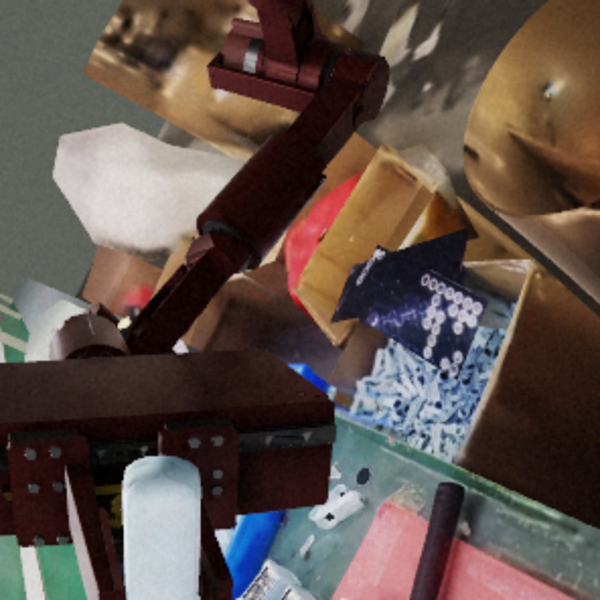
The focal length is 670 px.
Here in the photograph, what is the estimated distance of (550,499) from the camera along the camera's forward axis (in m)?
0.803

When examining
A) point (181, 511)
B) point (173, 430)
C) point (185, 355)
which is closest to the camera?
point (181, 511)

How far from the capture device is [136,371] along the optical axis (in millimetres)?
274

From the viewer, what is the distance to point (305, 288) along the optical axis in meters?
1.400

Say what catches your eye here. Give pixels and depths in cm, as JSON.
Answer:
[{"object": "dark sheet", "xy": [398, 307], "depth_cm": 96.9}]

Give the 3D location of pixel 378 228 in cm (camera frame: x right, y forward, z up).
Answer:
(16.7, 140.9, 15.2)

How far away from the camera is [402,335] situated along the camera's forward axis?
0.953m

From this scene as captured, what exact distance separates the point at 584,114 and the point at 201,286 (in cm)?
125.0

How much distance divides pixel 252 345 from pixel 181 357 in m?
1.460

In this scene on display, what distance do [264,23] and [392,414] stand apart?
2.153ft

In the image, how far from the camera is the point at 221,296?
1.757 metres

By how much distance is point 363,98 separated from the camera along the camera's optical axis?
58.9 cm

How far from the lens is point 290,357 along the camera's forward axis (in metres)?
1.821

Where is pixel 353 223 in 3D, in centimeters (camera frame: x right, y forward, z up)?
(11.3, 138.9, 15.8)

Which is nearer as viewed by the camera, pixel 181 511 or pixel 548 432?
pixel 181 511

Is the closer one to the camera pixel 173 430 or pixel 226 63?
pixel 173 430

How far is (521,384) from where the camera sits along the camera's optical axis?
766 mm

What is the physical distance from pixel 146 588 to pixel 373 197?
4.244 ft
